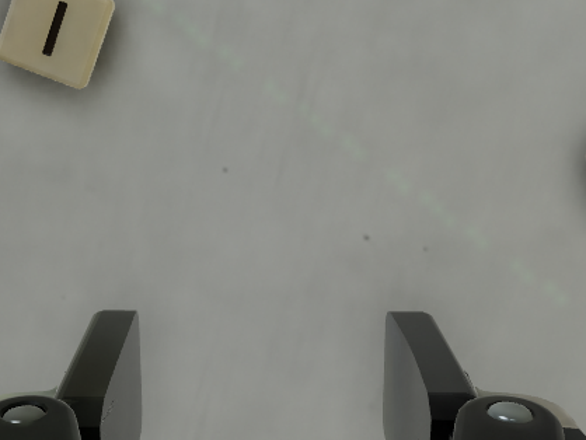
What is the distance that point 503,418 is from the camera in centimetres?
10.8

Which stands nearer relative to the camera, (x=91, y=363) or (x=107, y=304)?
(x=91, y=363)

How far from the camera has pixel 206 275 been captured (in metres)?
0.199

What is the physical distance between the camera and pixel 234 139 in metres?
0.192

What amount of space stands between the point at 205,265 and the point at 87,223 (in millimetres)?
27

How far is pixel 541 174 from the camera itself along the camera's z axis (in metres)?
0.198

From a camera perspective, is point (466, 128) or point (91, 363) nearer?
point (91, 363)

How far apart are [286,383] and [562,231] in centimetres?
6.9

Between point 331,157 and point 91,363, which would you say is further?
point 331,157

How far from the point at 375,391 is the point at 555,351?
0.041 meters

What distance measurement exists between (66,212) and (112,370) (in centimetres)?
7.7

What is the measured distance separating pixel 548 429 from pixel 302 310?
0.101m

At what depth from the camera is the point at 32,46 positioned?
0.179 meters

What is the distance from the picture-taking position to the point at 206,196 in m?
0.195

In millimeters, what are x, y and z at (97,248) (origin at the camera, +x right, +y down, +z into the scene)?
(-42, 6, 196)

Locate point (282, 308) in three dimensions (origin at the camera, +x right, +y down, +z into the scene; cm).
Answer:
(-0.2, 1.9, 20.2)

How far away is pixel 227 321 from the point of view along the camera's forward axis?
0.202 metres

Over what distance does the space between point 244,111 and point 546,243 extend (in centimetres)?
7.1

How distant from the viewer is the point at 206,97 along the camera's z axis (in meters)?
0.189

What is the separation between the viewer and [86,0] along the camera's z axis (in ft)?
0.584

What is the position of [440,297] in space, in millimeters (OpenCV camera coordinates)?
(32, 17, 203)
